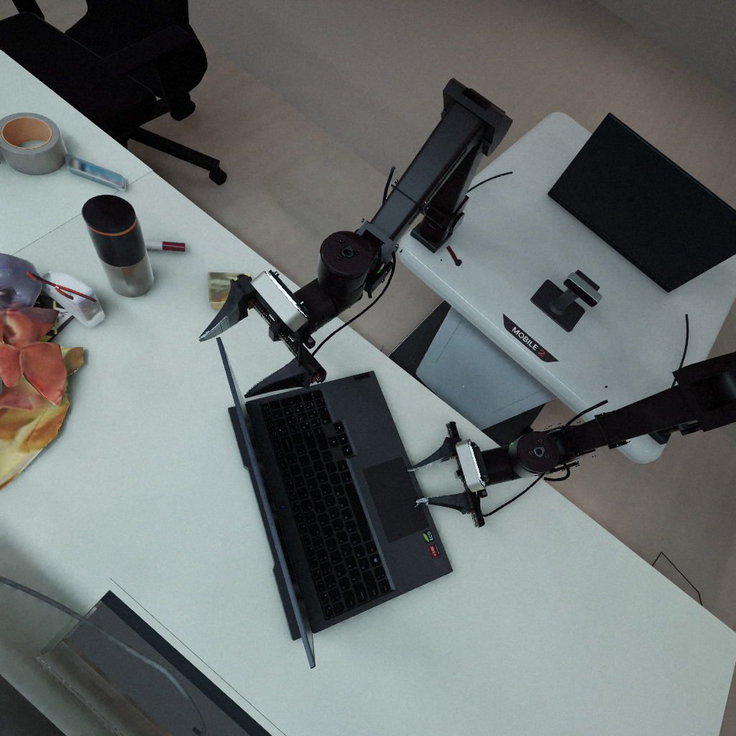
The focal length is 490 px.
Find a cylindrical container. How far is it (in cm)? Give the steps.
Pixel: (126, 259)
Opposite edges: (97, 254), (142, 236)
Span in pixels = sqrt((142 - 97)**2 + (254 - 236)**2) = 48 px
Actual span ~ 7.6 cm
Distance = focal length * actual span / span in pixels = 490 * 7.6 / 48 = 77.6 cm
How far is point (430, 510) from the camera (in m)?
0.81
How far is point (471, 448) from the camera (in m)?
0.72
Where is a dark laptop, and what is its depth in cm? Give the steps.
Pixel: (310, 501)
Opposite edges: (257, 505), (410, 462)
Span in pixels = sqrt((410 - 257)**2 + (505 - 462)**2) = 159 px
Actual span ~ 25.6 cm
Distance = focal length * actual span / span in pixels = 490 * 25.6 / 159 = 78.9 cm
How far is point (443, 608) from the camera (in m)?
0.75
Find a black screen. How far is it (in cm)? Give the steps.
Pixel: (640, 212)
Opposite edges: (577, 154), (718, 264)
Span in pixels = sqrt((718 - 577)**2 + (264 - 154)**2) = 179 px
Actual span ~ 38.0 cm
Distance = focal length * actual span / span in pixels = 490 * 38.0 / 179 = 104.0 cm
